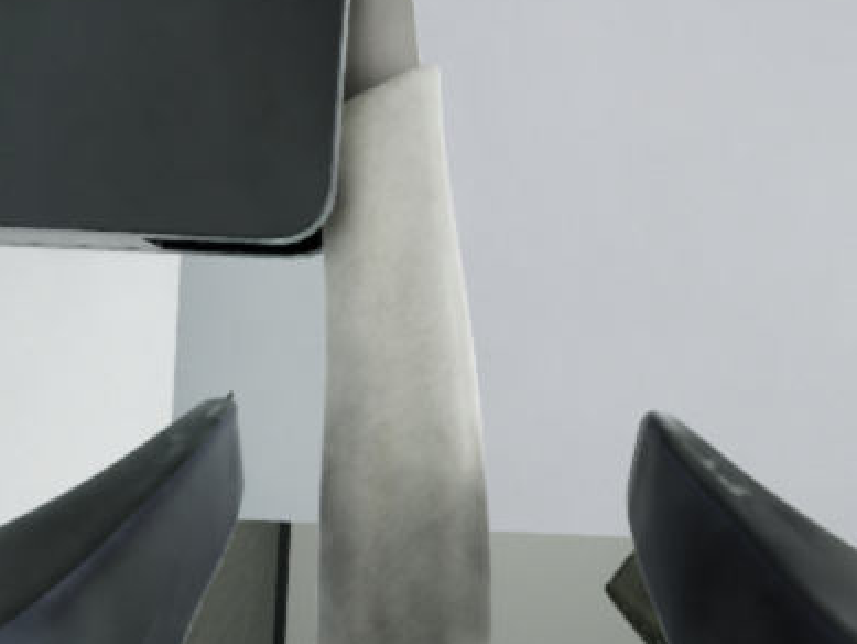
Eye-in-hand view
<question>What is the depth gap between the gripper fingertips and the spot at pixel [49, 122], along the approach direction only?</question>
<answer>13 mm.</answer>
<question>Lining up with the spot at pixel [49, 122] — what's the left/right and up/down move for the gripper?</question>
<answer>Left 66 mm, up 56 mm.</answer>
